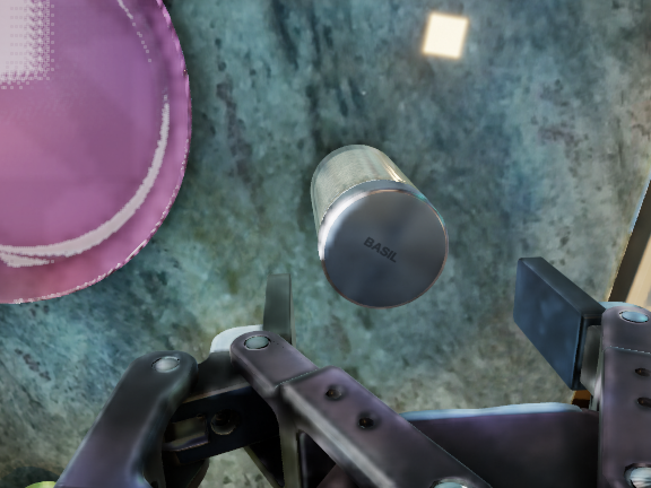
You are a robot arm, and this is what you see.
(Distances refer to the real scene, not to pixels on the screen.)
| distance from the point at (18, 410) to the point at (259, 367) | 266 mm |
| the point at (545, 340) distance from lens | 148 mm |
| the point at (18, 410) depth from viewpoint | 308 mm |
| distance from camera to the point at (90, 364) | 300 mm |
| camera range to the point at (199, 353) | 302 mm |
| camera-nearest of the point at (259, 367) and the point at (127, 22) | the point at (259, 367) |
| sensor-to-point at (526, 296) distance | 159 mm |
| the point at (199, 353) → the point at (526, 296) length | 195 mm |
